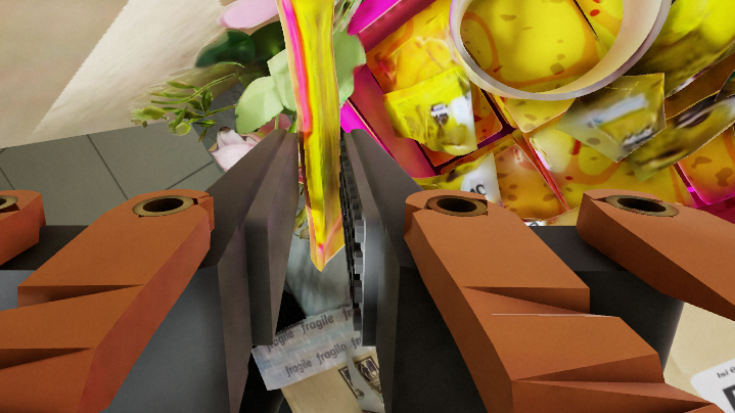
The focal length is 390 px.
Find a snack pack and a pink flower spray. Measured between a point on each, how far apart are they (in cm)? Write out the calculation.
Snack pack: at (450, 115), depth ≈ 23.2 cm
Pink flower spray: at (271, 90), depth ≈ 18.8 cm
Difference across the image ≈ 10.2 cm
Depth difference = 23.2 − 18.8 = 4.4 cm
Straight-line distance = √(difference across the image² + depth difference²) = √(10.2² + 4.4²) = 11.1 cm
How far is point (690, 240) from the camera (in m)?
0.033
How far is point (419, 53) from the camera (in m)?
0.244
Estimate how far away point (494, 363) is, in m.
0.020
